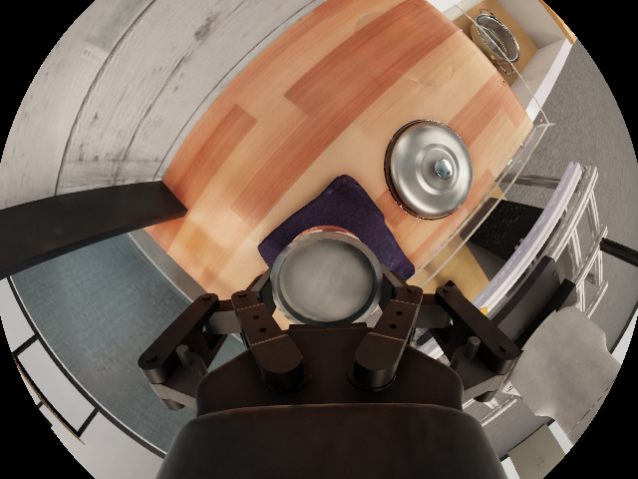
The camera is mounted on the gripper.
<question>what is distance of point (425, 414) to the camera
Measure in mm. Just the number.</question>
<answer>23</answer>
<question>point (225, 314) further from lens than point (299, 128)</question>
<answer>Nope</answer>
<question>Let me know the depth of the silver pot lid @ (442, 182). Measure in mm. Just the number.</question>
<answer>163</answer>
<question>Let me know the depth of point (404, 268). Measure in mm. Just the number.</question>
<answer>186</answer>
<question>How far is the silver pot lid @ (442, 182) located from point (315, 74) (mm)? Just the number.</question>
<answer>139</answer>
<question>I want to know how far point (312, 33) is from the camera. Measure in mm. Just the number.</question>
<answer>142</answer>
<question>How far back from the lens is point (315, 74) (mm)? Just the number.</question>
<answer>154</answer>
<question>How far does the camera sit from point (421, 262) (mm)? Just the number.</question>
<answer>196</answer>
